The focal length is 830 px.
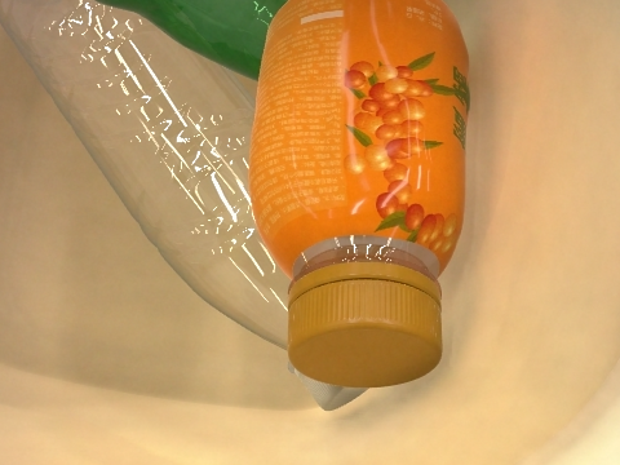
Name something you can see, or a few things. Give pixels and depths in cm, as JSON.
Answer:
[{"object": "orange plastic bottle", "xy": [393, 198], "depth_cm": 21.0}]

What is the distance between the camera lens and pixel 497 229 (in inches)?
8.11

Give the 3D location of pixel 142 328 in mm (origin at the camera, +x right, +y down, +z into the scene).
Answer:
(-68, 39, 338)

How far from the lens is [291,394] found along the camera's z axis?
0.328 metres

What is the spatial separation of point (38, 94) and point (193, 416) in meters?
0.164

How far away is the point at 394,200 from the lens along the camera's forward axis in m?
0.210

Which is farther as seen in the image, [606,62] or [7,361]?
[7,361]

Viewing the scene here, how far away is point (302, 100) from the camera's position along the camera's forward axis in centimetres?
22.9

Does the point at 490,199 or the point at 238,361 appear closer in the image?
the point at 490,199

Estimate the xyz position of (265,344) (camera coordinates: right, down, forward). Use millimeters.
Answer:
(-18, 46, 338)

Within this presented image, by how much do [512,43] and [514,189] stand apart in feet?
0.159

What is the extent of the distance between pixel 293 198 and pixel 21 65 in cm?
18.6

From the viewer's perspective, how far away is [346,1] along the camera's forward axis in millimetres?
241

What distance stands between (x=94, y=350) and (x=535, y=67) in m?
0.214

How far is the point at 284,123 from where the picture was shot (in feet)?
0.746

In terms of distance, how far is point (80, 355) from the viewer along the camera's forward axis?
33.2cm

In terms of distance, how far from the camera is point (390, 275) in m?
0.204

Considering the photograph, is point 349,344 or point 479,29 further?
point 479,29
